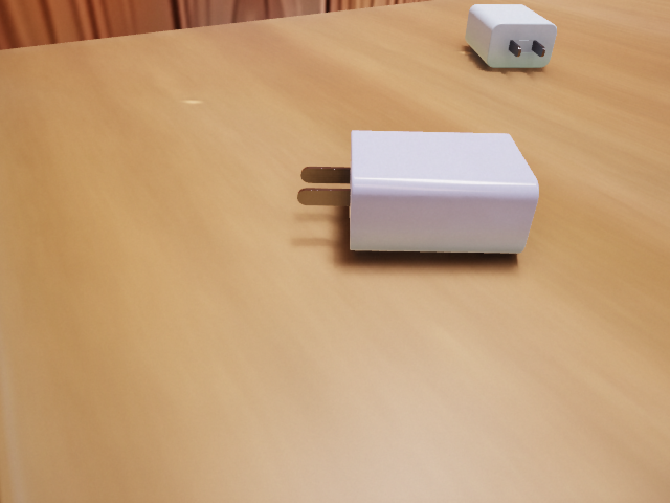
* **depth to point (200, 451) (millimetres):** 94
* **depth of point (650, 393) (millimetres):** 104
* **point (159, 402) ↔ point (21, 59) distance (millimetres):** 260
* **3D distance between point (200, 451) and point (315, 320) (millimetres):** 39
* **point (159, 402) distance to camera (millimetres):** 103
